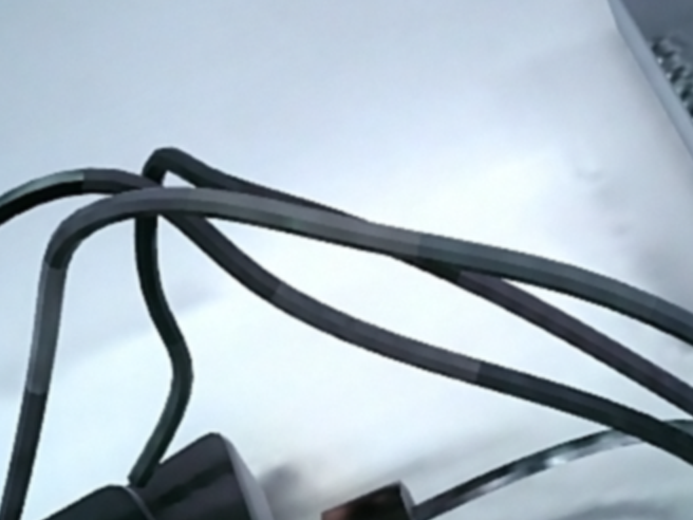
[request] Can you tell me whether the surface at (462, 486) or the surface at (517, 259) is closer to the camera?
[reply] The surface at (517, 259).
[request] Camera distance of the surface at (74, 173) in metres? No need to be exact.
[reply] About 0.34 m.
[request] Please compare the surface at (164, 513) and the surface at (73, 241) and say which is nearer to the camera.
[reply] The surface at (73, 241).
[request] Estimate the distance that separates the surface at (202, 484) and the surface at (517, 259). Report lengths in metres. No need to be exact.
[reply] About 0.14 m.
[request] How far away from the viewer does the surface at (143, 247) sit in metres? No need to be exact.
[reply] About 0.38 m.
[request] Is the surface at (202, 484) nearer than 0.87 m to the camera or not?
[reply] Yes.
